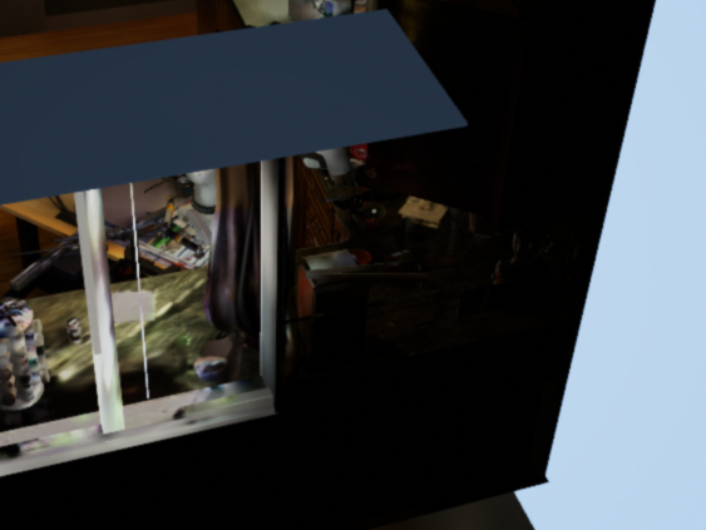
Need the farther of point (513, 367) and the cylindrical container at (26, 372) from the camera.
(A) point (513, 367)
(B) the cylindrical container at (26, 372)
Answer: (A)
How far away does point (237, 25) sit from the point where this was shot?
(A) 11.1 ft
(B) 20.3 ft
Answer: (B)
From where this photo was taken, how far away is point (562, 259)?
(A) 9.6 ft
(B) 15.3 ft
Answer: (B)
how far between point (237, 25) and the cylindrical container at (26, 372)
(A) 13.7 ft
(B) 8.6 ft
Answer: (B)
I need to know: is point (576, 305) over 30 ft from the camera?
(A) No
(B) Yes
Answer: (A)
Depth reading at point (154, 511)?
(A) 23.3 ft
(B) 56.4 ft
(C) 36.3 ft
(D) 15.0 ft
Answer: (D)
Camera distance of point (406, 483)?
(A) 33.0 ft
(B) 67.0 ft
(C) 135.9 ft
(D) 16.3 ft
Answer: (D)
